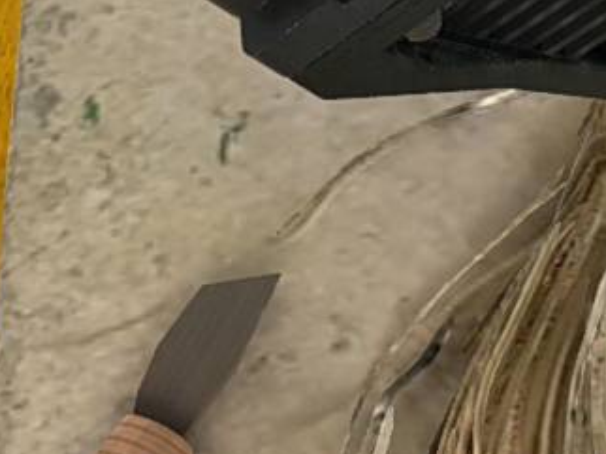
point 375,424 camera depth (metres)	0.341
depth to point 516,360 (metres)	0.333
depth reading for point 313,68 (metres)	0.226
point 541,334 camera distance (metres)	0.335
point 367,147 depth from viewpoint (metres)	0.395
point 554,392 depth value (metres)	0.324
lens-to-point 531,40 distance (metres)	0.248
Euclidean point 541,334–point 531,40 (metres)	0.106
